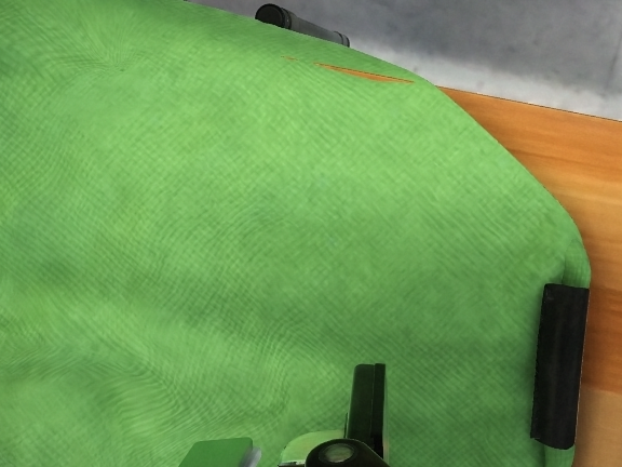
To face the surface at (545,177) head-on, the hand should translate 0.4 inches to the right and 1.8 inches up.
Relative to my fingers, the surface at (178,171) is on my left.
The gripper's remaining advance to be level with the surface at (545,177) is 1.3 inches.
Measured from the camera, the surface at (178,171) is 7.6 inches away.
